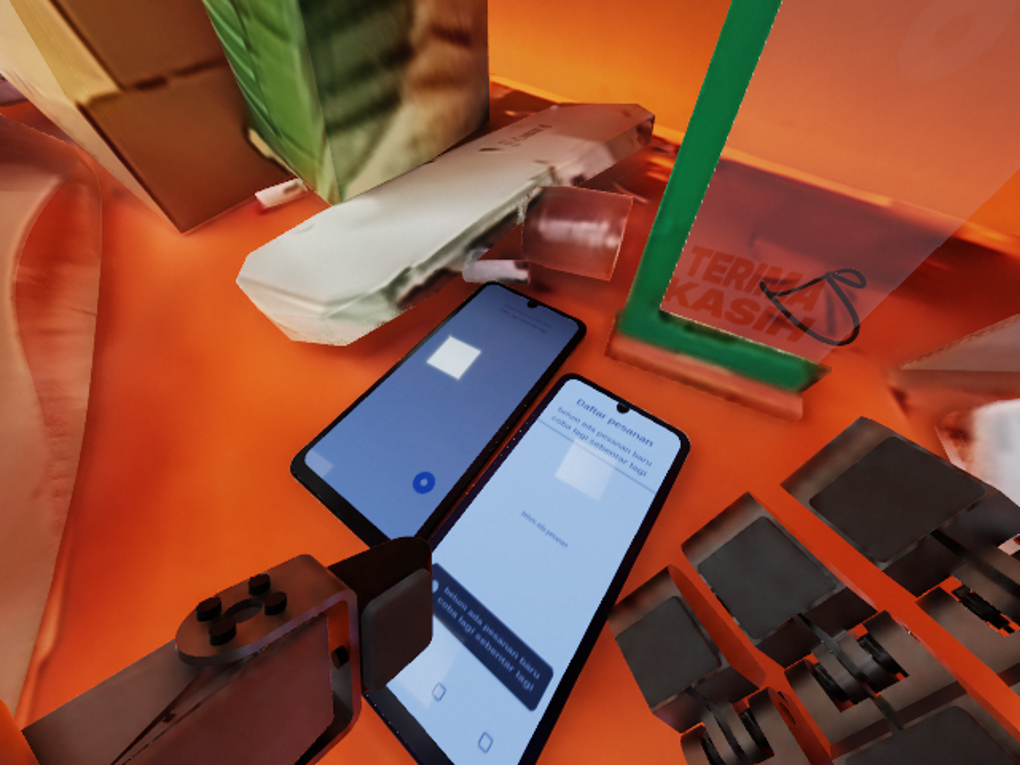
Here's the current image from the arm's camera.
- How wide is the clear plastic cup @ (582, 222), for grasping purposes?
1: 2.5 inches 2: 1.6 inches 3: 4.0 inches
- 1
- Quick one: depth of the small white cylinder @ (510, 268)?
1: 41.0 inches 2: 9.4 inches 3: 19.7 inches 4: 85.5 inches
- 2
